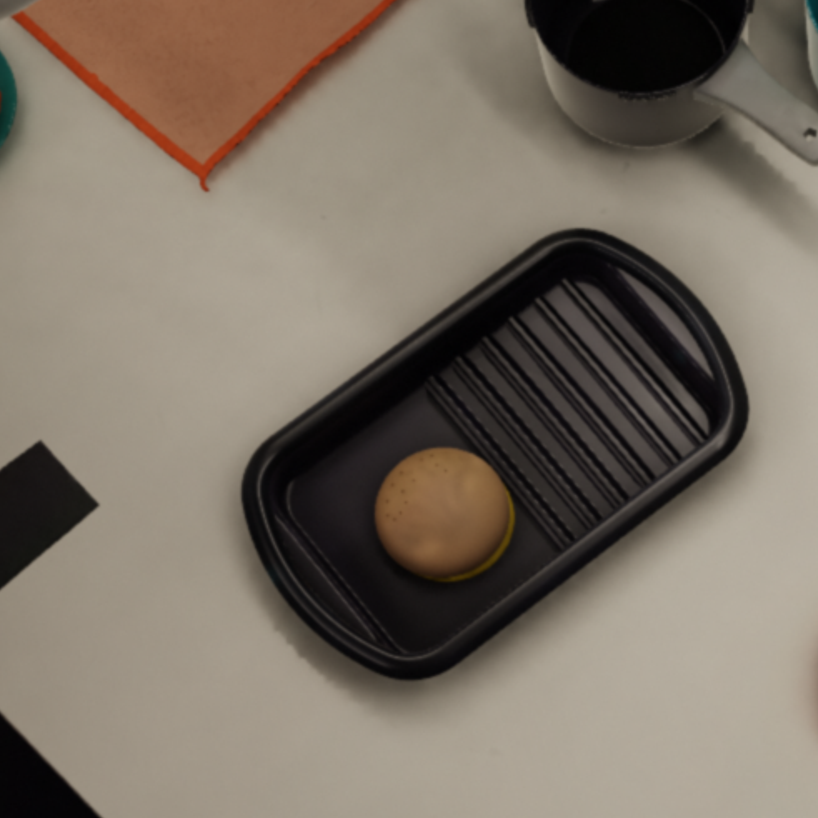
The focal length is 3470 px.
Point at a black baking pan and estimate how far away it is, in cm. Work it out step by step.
Position in the image: (502, 377)
Endpoints: (289, 605), (697, 299)
Size in pixels = sqrt((697 - 289)**2 + (605 - 299)**2) = 510 px
Real size ~ 25.8 cm
Distance = focal length * real size / size in pixels = 3470 * 25.8 / 510 = 175.5 cm
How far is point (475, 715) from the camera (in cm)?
173.4
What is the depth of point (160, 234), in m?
1.827
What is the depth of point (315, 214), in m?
1.831
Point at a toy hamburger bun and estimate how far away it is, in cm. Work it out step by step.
Position in the image: (448, 522)
Endpoints: (375, 513), (509, 513)
Size in pixels = 509 - 375 = 134 px
Real size ~ 6.7 cm
Distance = focal length * real size / size in pixels = 3470 * 6.7 / 134 = 173.5 cm
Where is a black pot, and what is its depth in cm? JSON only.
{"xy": [650, 57], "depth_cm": 186.0}
